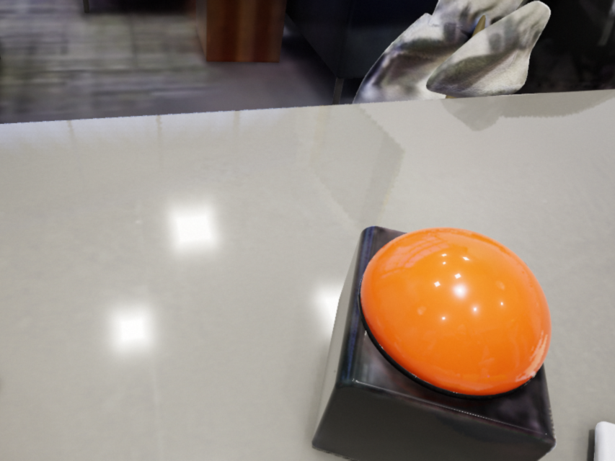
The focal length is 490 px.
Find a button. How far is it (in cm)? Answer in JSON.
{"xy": [437, 361], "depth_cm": 20.6}
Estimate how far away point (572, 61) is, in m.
0.659
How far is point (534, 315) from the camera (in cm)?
20.9
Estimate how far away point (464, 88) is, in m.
0.596
